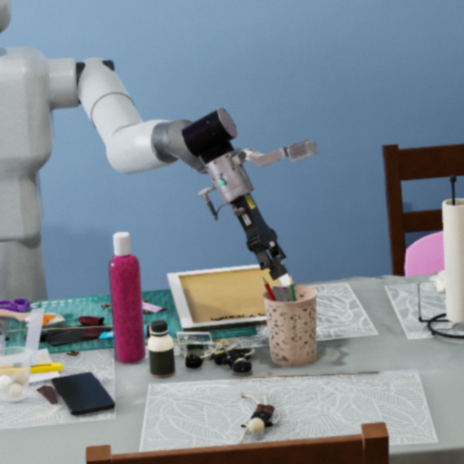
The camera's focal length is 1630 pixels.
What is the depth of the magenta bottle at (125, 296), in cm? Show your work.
Physical span ≈ 19.5 cm
Opposite edges: (123, 255), (130, 363)
Span in pixels = √((130 − 123)² + (363 − 255)²) = 108 px
Distance from the camera = focal length × physical span / span in pixels = 1630 × 19.5 / 108 = 294.3 cm
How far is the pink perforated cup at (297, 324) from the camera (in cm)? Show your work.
Physical span ≈ 8.2 cm
Opposite edges: (268, 329), (316, 322)
Span in pixels = √((316 − 268)² + (329 − 322)²) = 49 px
Distance from the camera = focal length × physical span / span in pixels = 1630 × 8.2 / 49 = 272.8 cm
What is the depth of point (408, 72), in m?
3.67
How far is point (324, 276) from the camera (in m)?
3.79
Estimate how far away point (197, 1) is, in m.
3.60
